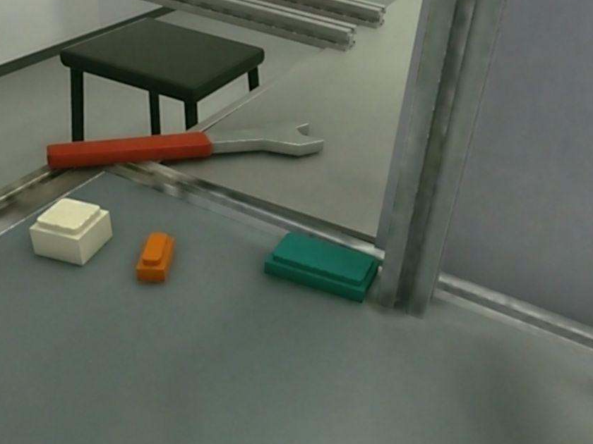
At what distance from the camera does the teal toy brick at 294,251 appear? Tell me briefly.
It's about 37.3 cm away.
Given 22 cm, is the cream toy brick at 75,238 nearer the camera than that? True or false?
False
closest to cam between the orange toy brick at 147,269 and the wrench at 131,149? Tell me briefly.
The orange toy brick is nearer.
Depth of pixel 509,12 from the viewer? Tell me briefly.
Depth: 29.2 cm.
